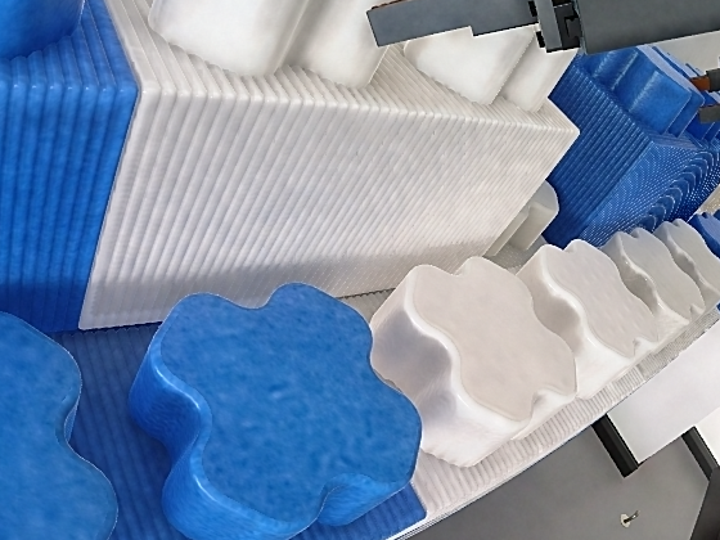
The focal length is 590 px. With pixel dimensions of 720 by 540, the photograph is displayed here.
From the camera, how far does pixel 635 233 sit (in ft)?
1.922

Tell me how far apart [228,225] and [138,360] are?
89 mm

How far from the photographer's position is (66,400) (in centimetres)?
20.1

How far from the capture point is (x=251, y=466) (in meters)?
0.224

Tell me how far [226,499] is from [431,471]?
153 millimetres

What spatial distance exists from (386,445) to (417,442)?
0.018 metres

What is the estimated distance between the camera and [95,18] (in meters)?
0.198

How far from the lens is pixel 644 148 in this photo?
19.15 inches

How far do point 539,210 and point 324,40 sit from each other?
327mm

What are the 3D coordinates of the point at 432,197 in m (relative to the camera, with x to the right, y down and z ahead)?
(0.043, -0.041, 0.338)

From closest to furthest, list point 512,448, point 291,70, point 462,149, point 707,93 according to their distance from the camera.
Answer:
1. point 291,70
2. point 462,149
3. point 512,448
4. point 707,93

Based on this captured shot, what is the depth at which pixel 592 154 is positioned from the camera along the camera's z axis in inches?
20.83

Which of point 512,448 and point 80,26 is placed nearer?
point 80,26

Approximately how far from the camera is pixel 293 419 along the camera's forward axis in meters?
0.248

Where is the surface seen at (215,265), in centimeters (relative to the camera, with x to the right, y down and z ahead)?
(-7.2, -0.2, 28.6)

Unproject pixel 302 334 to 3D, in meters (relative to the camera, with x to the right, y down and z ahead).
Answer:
(-0.027, 0.032, 0.282)

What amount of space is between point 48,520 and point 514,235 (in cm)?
45.1

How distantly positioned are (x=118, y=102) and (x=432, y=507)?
0.263m

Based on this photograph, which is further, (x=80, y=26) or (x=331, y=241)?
(x=331, y=241)

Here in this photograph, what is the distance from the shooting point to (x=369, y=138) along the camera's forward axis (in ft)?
0.868

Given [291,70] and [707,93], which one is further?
[707,93]

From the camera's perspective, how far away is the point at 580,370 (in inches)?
16.55

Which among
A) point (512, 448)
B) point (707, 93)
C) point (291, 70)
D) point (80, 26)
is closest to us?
point (80, 26)
